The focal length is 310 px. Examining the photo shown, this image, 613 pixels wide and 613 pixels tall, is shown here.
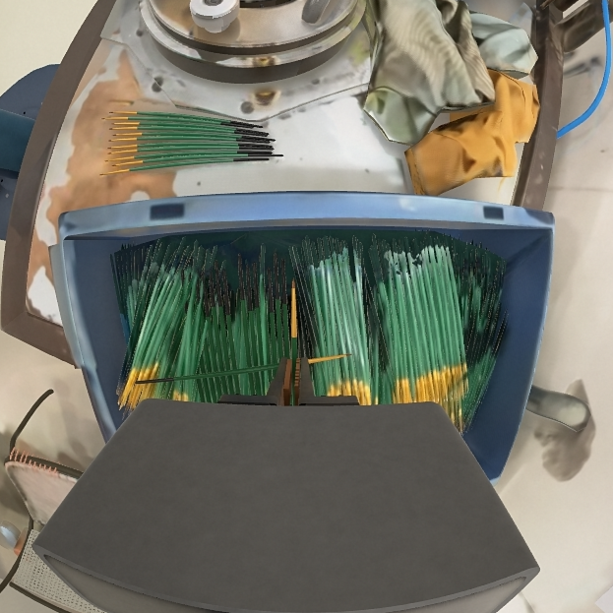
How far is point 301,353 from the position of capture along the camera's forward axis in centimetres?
26.4

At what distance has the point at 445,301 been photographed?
262 mm

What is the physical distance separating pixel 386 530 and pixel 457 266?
24.6 cm

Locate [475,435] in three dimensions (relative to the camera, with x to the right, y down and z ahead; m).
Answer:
(0.219, 0.167, 0.340)

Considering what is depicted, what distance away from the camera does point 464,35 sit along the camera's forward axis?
213mm

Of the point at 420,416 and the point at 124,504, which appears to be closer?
the point at 124,504

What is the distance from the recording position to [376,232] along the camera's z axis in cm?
24.8

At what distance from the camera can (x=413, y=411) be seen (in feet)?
0.372

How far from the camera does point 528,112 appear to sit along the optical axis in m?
0.254

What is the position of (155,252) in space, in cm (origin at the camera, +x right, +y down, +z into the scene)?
(-11.6, -4.2, 22.0)

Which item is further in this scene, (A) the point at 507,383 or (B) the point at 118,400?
(A) the point at 507,383

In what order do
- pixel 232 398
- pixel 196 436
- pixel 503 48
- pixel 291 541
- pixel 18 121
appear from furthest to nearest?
pixel 18 121
pixel 503 48
pixel 232 398
pixel 196 436
pixel 291 541

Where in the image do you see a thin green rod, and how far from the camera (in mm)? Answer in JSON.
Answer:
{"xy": [219, 298], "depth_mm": 232}

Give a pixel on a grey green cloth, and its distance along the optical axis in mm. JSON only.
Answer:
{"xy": [419, 43], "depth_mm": 223}

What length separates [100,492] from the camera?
0.066m

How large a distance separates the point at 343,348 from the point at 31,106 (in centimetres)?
106.9

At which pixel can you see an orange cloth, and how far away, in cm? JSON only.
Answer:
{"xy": [441, 149], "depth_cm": 25.2}

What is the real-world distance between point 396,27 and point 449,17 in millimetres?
68

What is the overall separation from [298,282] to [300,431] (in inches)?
5.66

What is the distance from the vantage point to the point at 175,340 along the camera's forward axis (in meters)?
0.232
